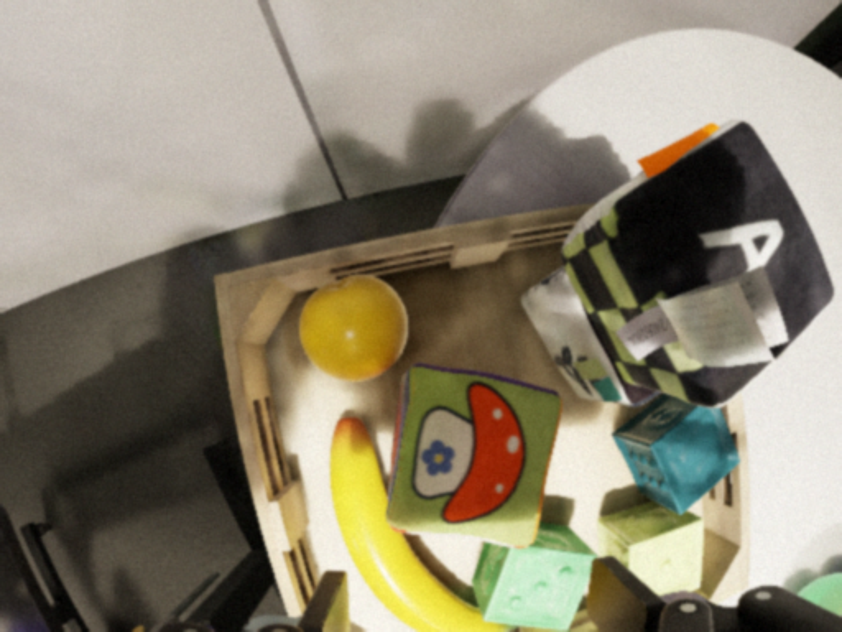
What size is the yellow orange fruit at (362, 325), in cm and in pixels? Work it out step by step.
Real size ≈ 6.0 cm
Edges: (304, 348), (406, 309)
Size in pixels = √((406 - 304)² + (348 - 309)²) = 109 px
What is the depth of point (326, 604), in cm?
8.8
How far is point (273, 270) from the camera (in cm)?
22.8
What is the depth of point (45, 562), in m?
0.822
